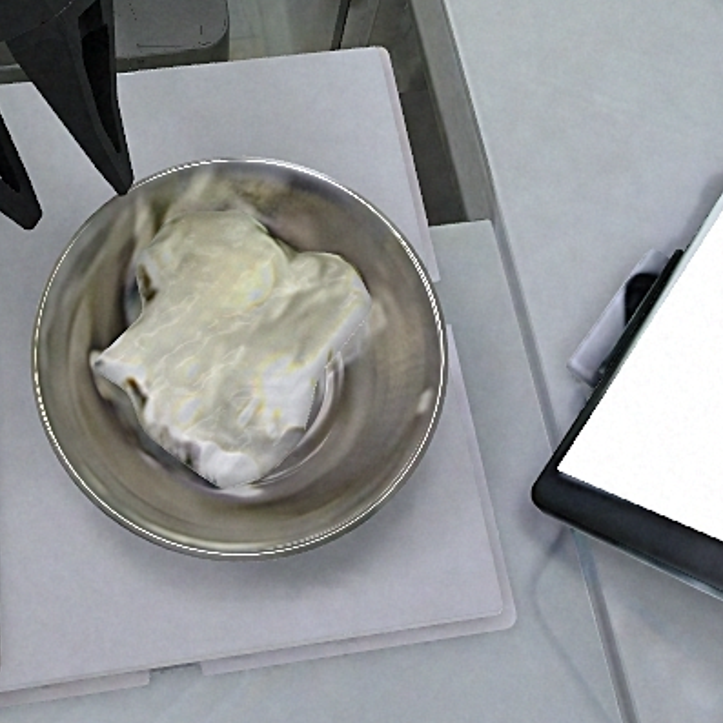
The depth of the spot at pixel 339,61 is 0.510 meters.
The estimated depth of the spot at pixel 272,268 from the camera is 0.424 meters.
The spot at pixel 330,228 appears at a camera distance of 0.430 meters.
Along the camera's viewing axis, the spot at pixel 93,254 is 0.393 meters out.
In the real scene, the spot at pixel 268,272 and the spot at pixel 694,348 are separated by 0.218 meters, point to point.
